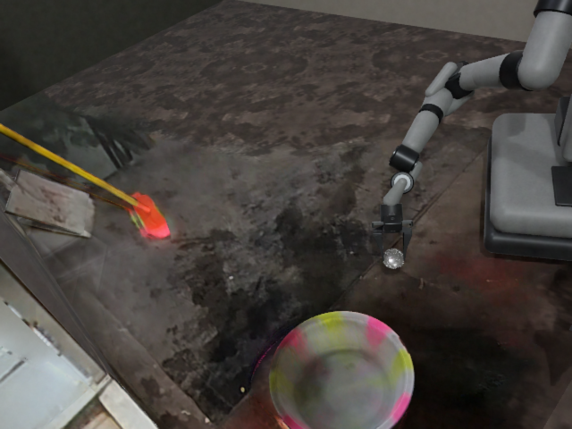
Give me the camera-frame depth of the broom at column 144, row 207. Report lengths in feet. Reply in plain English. Depth: 5.3 ft.
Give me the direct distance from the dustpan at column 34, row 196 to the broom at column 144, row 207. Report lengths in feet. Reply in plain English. roughly 1.4 ft
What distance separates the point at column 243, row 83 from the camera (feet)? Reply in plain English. About 7.8 ft from the camera.
